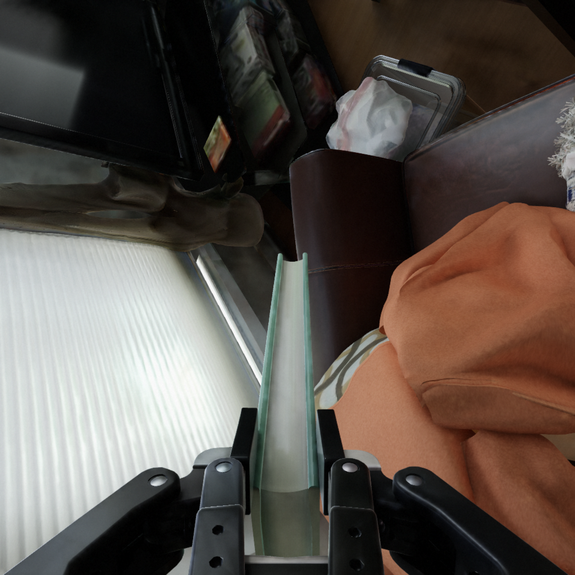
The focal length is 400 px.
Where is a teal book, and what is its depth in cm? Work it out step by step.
Position in the image: (283, 392)
Edges: (258, 405), (315, 405)
Span in the image = 315 − 258 = 57 px
Real span ≈ 2.6 cm
Distance = focal length × real span ÷ span in the image = 400 × 2.6 ÷ 57 = 18.2 cm
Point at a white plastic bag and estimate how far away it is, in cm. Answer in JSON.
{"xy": [363, 124], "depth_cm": 105.7}
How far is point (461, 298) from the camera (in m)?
0.460
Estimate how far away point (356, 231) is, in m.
0.771
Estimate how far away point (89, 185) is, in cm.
120.4
